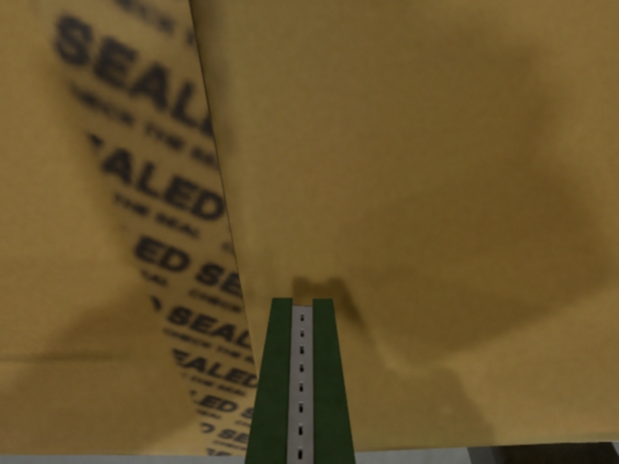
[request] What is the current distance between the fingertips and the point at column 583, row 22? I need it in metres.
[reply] The separation between the fingertips and the point at column 583, row 22 measures 0.087 m.
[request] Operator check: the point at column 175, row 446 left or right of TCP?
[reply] In this image, the point at column 175, row 446 sits on the gripper's left.
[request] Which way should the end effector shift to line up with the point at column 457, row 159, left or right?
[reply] In the photo, the point at column 457, row 159 is found to the right of the gripper.
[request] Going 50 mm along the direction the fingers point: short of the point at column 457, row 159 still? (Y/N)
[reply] N
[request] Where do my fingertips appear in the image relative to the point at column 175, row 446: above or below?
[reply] In the image, the fingertips are above the point at column 175, row 446.
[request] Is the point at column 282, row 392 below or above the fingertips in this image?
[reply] In the image, the point at column 282, row 392 is below the fingertips.
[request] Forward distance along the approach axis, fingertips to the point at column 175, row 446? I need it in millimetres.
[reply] Along the gripper's pointing direction, the point at column 175, row 446 lies ahead of the fingertips by 17 mm.
